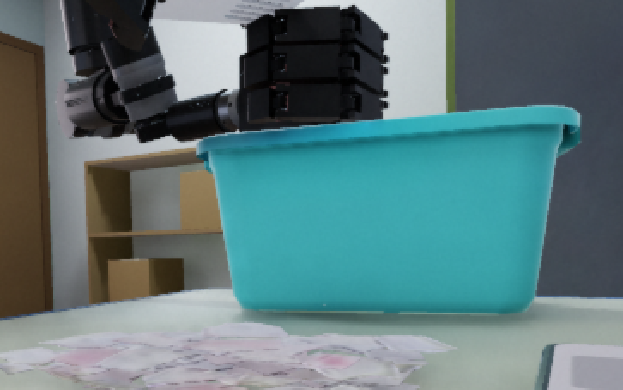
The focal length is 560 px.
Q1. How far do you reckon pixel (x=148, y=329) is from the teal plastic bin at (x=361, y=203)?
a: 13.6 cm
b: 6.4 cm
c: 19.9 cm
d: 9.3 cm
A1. a: 13.6 cm

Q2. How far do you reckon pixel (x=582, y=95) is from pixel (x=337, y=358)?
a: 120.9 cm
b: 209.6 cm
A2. a: 120.9 cm

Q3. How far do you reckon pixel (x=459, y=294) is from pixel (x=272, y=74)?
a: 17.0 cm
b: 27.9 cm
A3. b: 27.9 cm

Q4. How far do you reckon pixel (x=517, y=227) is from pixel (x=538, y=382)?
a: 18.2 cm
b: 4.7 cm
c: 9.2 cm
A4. a: 18.2 cm

